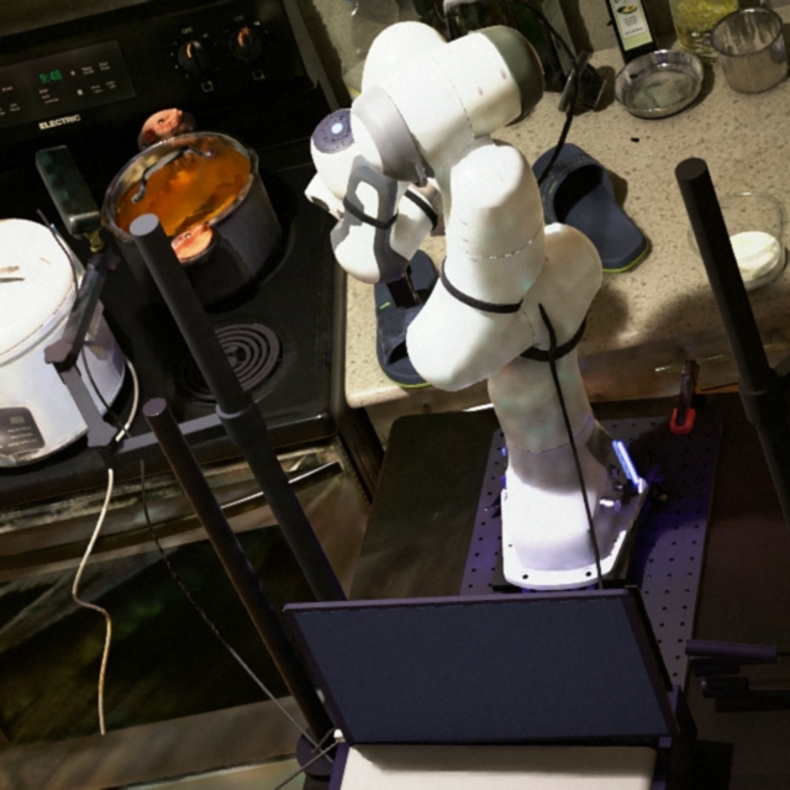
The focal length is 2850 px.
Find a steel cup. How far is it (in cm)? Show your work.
Location: (756, 53)
Edges: (743, 8), (753, 93)
Span in the image = sqrt((753 - 743)^2 + (93 - 8)^2) = 86 px
Real span: about 12.3 cm
Depth = focal length * real span / span in the image = 2850 * 12.3 / 86 = 407.6 cm
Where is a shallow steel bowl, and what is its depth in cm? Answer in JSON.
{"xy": [670, 75], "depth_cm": 410.2}
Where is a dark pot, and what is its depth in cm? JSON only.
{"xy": [253, 231], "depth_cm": 394.6}
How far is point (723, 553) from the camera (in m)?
3.463
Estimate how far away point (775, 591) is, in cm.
339.7
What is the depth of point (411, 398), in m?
3.891
